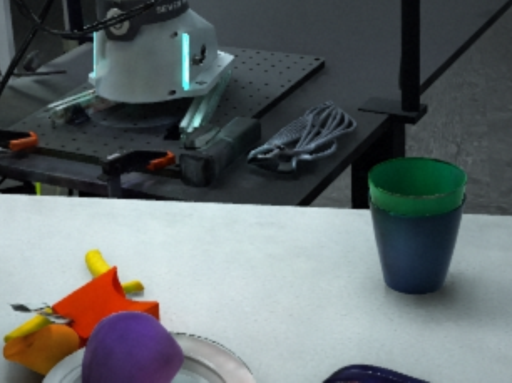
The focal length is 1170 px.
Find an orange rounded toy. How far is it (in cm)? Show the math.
Position in the image: (51, 348)
Opposite edges: (15, 337), (78, 342)
Span in the image = √((78 − 15)² + (342 − 337)²) = 63 px
Real span ≈ 5.1 cm
Depth = focal length × real span / span in the image = 1170 × 5.1 / 63 = 94.7 cm
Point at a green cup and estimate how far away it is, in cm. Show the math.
Position in the image: (395, 191)
Opposite edges: (369, 186), (465, 186)
Span in the image = 465 − 369 = 96 px
Real span ≈ 7.5 cm
Depth = focal length × real span / span in the image = 1170 × 7.5 / 96 = 91.4 cm
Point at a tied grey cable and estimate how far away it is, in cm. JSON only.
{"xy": [312, 117], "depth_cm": 157.3}
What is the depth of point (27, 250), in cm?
109.4
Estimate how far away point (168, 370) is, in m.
0.821
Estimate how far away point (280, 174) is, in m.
1.456
